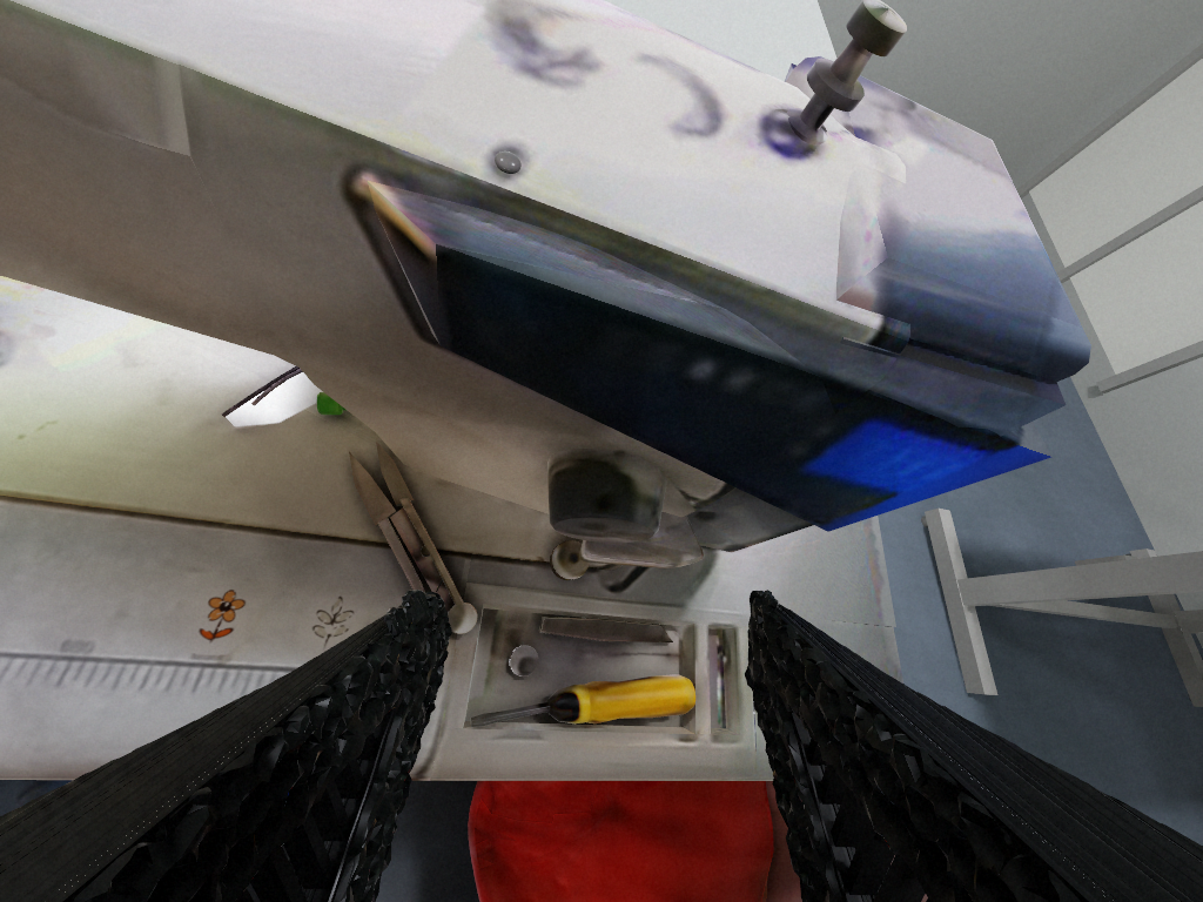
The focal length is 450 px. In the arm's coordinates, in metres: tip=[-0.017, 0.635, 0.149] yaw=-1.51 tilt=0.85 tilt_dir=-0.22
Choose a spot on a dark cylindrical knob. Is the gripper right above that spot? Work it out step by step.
Dark cylindrical knob: pixel (623, 506)
Where the gripper would land: (499, 631)
Offset right in the image ~ 0.030 m
Offset up in the image ~ 0.044 m
Image right, in the arm's axes = (cos(yaw), sin(yaw)) = (cos(-1.51), sin(-1.51)) = (0.061, -0.998)
Image up, in the arm's axes = (-sin(yaw), cos(yaw)) = (0.998, 0.061)
Move = offset right * image right + offset up * image up = 0.030 * (0.061, -0.998) + 0.044 * (0.998, 0.061) = (0.046, -0.027) m
Goal = tip + move = (-0.017, 0.635) + (0.046, -0.027) = (0.029, 0.608) m
Length of the move = sqrt(0.046**2 + (-0.027)**2) = 0.053 m
Lined up (within 0.02 m)? 0.053 >= 0.02, so no
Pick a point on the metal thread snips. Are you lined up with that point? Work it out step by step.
Metal thread snips: pixel (422, 550)
Where the gripper would land: (499, 631)
Offset right in the image ~ -0.050 m
Offset up in the image ~ 0.041 m
Image right, in the arm's axes = (cos(yaw), sin(yaw)) = (cos(-1.51), sin(-1.51)) = (0.061, -0.998)
Image up, in the arm's axes = (-sin(yaw), cos(yaw)) = (0.998, 0.061)
Move = offset right * image right + offset up * image up = -0.050 * (0.061, -0.998) + 0.041 * (0.998, 0.061) = (0.038, 0.052) m
Goal = tip + move = (-0.017, 0.635) + (0.038, 0.052) = (0.021, 0.687) m
Length of the move = sqrt(0.038**2 + 0.052**2) = 0.064 m
Lined up (within 0.02 m)? 0.064 >= 0.02, so no
